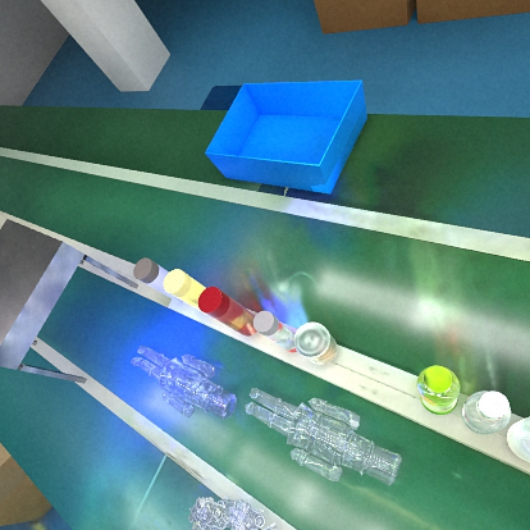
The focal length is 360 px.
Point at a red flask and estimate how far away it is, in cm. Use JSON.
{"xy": [211, 300], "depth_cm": 77.4}
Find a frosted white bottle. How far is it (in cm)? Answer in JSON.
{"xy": [528, 439], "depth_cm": 51.5}
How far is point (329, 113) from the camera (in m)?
1.073
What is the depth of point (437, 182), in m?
0.867
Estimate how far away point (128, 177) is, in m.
1.431
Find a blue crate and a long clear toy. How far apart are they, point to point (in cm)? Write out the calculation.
Blue crate: at (273, 144), depth ≈ 114.7 cm
Long clear toy: at (310, 426), depth ≈ 72.8 cm
Offset in the image plane ≈ 75.1 cm
Depth offset = 114.7 - 72.8 = 41.9 cm
Straight-line distance = sqrt(offset in the image plane^2 + depth offset^2) = sqrt(75.1^2 + 41.9^2) = 86.0 cm
